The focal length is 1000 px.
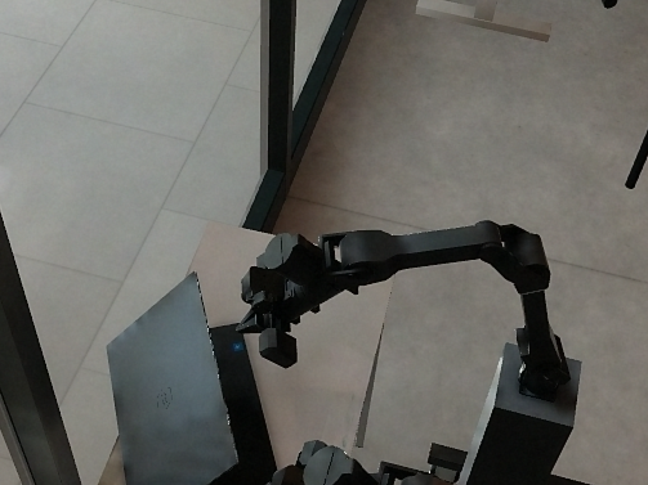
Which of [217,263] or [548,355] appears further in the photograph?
[217,263]

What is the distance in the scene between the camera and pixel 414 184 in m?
3.17

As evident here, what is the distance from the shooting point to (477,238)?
4.678 ft

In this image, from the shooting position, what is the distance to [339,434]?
1768mm

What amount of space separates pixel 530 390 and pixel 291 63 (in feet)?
4.21

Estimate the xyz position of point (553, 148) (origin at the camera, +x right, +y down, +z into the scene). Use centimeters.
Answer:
(76.0, -31.2, 330.5)

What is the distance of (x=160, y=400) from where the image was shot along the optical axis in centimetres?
167.7

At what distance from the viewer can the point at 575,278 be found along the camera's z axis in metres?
2.96

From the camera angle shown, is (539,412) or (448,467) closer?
(539,412)

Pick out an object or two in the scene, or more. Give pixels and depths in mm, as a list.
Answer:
- black laptop (186, 427): 1610 mm

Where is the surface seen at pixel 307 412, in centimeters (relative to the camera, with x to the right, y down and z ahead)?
(-3.0, 30.4, 179.2)

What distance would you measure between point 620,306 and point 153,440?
1697mm

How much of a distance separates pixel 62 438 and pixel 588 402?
61.10 inches

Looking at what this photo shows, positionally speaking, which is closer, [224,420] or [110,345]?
[224,420]

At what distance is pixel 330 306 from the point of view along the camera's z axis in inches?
76.46

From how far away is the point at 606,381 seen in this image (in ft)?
8.98

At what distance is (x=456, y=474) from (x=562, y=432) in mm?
771

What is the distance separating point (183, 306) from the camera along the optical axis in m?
1.72
